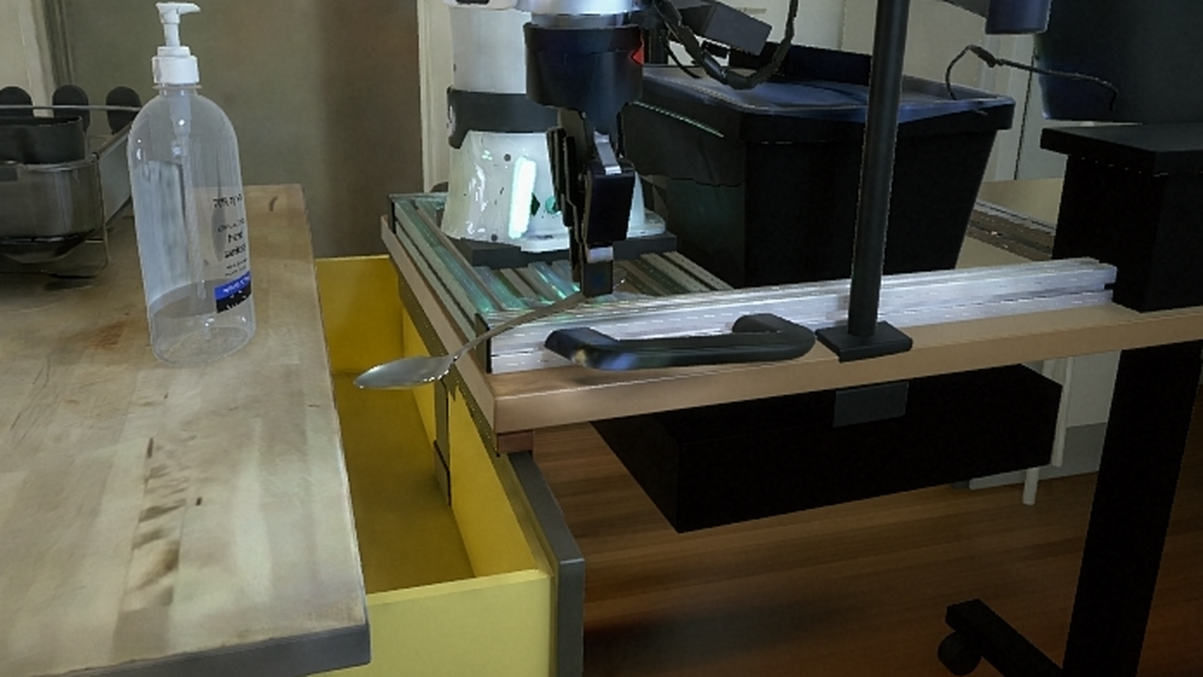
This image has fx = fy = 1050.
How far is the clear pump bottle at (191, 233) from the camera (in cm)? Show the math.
Real size ≈ 20.9 cm
Opposite edges: (175, 84), (206, 361)
Size in pixels = √((206 - 175)² + (361 - 84)²) = 279 px
Distance = focal length · real size / size in pixels = 1050 · 20.9 / 279 = 78.7 cm
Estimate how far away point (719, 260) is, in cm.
102.2
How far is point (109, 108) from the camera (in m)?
1.243
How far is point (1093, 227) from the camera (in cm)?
106.9
